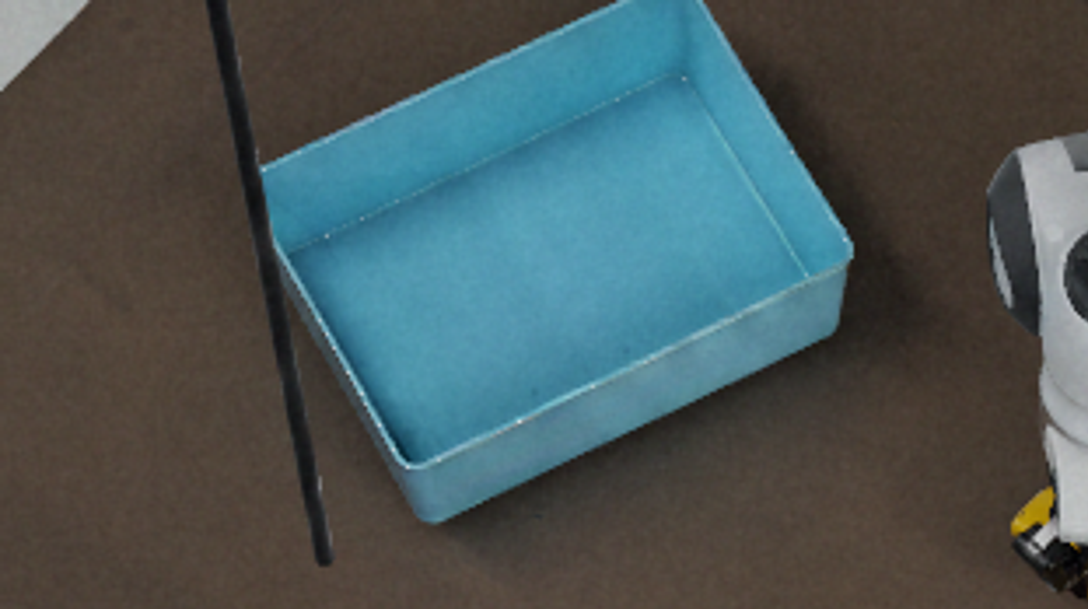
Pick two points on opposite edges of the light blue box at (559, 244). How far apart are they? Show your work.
True size: about 33.2 cm
Endpoints: (325, 356), (785, 136)
Apparent size = sqrt((785 - 325)^2 + (356 - 136)^2) = 510 px
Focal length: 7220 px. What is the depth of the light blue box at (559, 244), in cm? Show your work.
Depth = focal length * true size / apparent size = 7220 * 33.2 / 510 = 470.0 cm
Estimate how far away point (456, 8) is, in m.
4.74
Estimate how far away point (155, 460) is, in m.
4.59
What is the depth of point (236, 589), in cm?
455.4
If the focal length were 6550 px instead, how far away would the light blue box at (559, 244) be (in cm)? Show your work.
Depth = focal length * true size / apparent size = 6550 * 33.2 / 510 = 426.4 cm
